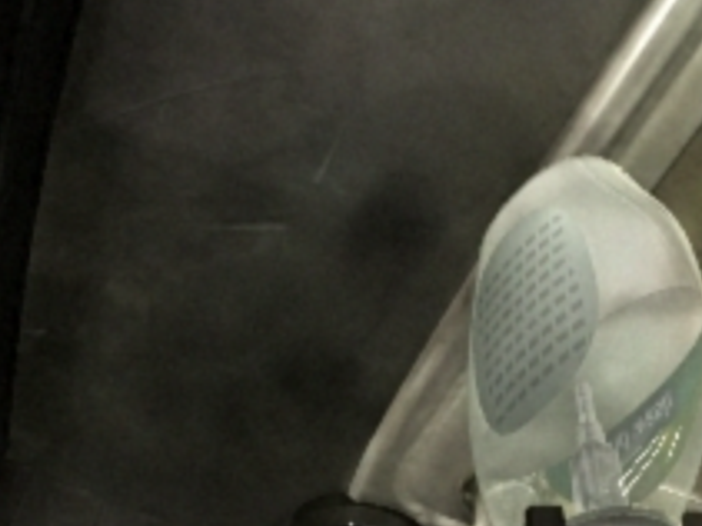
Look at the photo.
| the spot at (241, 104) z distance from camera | 30.2 centimeters |
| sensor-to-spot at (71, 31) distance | 28.8 centimeters |
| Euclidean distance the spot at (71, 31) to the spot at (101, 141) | 4.8 centimeters |
